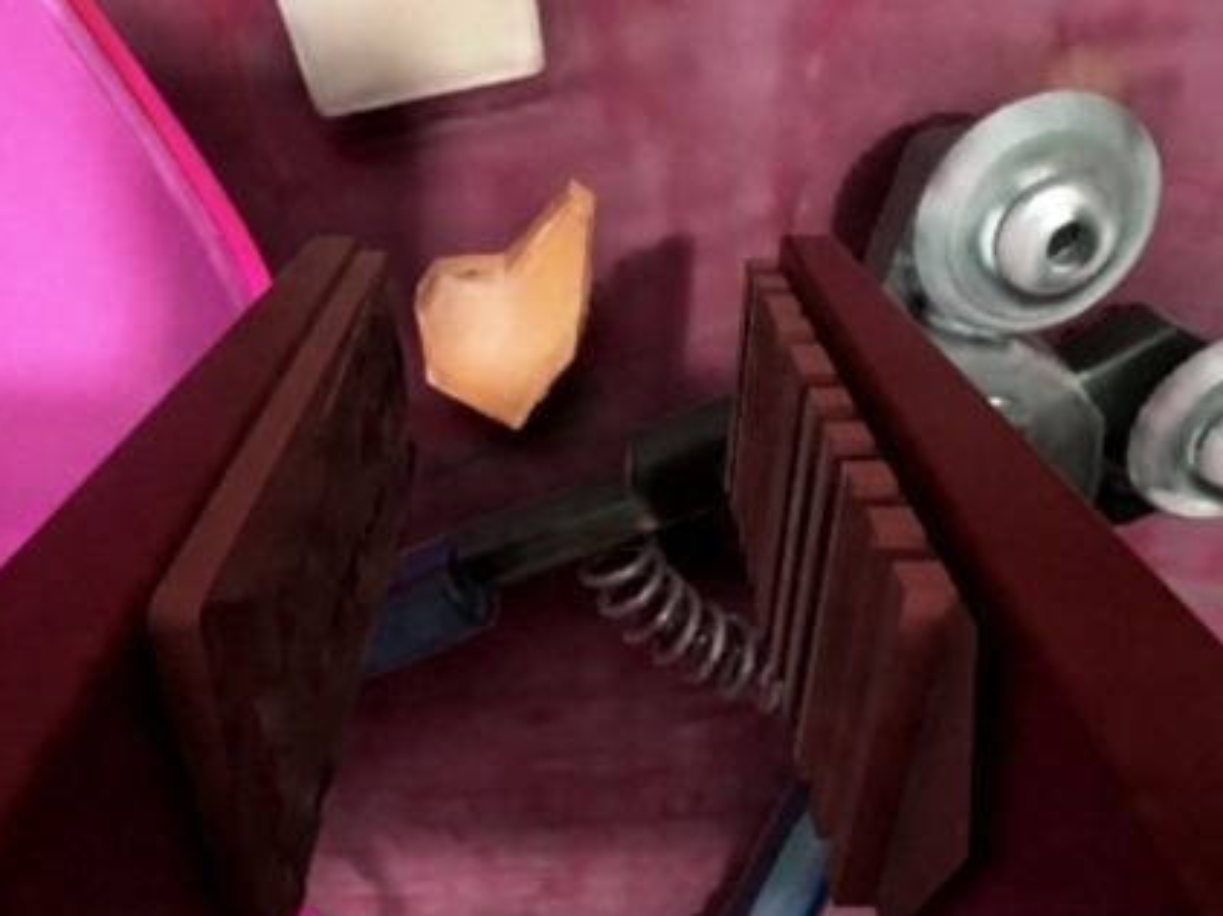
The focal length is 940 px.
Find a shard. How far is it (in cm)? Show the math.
Position in the image: (485, 360)
Opposite edges: (441, 390), (593, 197)
Size in the image = sqrt((593 - 441)**2 + (390 - 197)**2) = 246 px
Real size ~ 2.7 cm
Depth = focal length * real size / size in the image = 940 * 2.7 / 246 = 10.3 cm
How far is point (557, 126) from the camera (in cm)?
9.7
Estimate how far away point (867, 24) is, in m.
0.092
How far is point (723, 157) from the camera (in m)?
0.099
